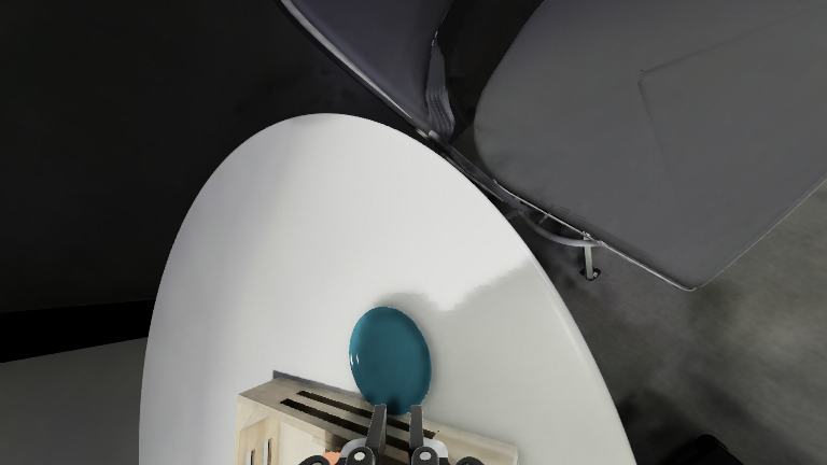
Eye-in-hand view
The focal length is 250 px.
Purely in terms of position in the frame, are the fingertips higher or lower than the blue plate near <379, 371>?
lower
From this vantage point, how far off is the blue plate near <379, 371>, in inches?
9.9 in
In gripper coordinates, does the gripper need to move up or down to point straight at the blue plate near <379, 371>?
down
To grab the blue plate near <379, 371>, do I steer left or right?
left
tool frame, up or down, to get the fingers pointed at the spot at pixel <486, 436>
down
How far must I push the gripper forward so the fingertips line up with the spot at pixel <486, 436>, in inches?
1.9 in
